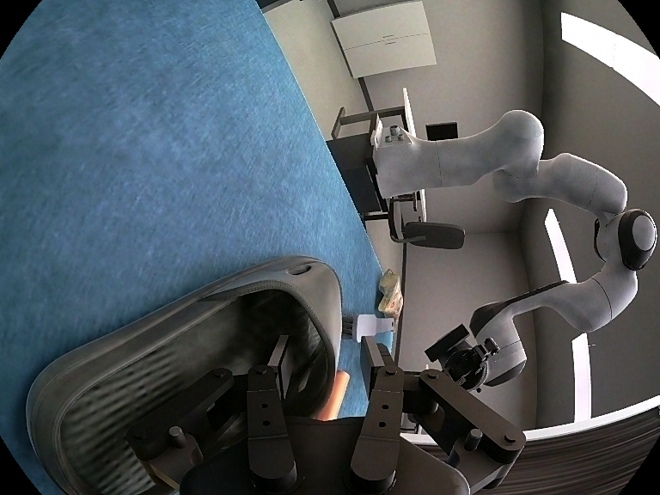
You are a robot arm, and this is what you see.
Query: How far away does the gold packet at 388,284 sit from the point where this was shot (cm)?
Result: about 52.5 cm
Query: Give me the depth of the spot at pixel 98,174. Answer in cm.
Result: about 8.2 cm
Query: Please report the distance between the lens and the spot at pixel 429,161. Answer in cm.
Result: about 50.8 cm
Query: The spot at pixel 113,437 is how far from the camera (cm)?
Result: about 6.0 cm
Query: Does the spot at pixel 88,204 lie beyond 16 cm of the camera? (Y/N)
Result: N
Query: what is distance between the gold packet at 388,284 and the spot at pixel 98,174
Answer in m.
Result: about 0.509 m
